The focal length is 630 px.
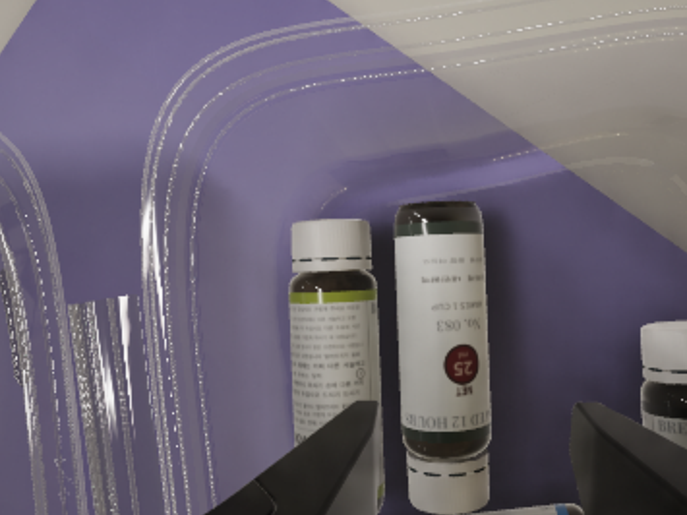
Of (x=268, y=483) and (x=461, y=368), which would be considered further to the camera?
(x=461, y=368)

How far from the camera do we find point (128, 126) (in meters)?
0.202

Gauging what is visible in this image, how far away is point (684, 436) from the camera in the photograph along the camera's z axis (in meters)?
0.145

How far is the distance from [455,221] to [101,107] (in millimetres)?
120

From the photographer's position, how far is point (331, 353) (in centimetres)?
16.1

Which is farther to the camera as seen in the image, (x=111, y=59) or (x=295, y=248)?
(x=111, y=59)

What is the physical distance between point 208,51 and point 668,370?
15.9 cm

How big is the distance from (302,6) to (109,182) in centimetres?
8.1

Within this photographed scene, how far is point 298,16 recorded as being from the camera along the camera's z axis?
0.191 metres

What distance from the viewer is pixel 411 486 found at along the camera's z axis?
0.164m

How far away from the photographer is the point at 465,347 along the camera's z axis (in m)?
0.156

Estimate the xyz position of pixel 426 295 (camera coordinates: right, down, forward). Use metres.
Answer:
(0.021, 0.010, 0.157)

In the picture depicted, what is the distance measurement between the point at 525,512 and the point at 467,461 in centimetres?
2.3

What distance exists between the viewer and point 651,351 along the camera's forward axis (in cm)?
15.3

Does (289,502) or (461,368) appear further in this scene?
(461,368)

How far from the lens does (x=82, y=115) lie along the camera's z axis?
205 mm

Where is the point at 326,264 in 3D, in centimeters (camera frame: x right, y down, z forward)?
(-0.4, 0.2, 16.3)

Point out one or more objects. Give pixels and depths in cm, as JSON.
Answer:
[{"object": "bottle", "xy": [442, 372], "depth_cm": 15.6}]
